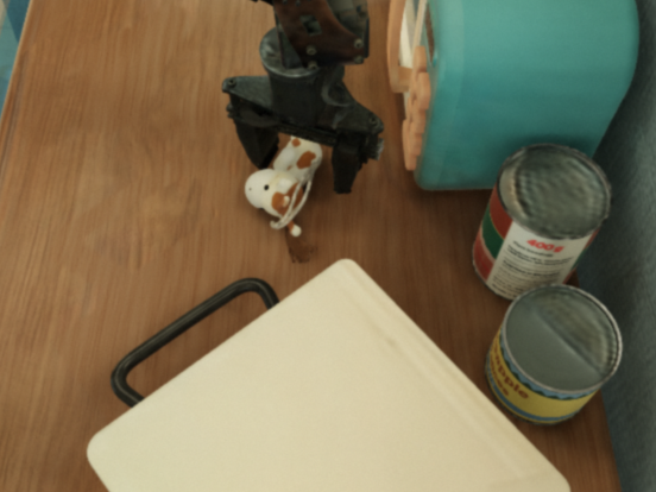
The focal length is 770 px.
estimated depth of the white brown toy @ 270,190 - 48 cm.
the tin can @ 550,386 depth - 39 cm.
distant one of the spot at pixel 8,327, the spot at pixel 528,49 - The spot at pixel 8,327.
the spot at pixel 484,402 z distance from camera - 34 cm.
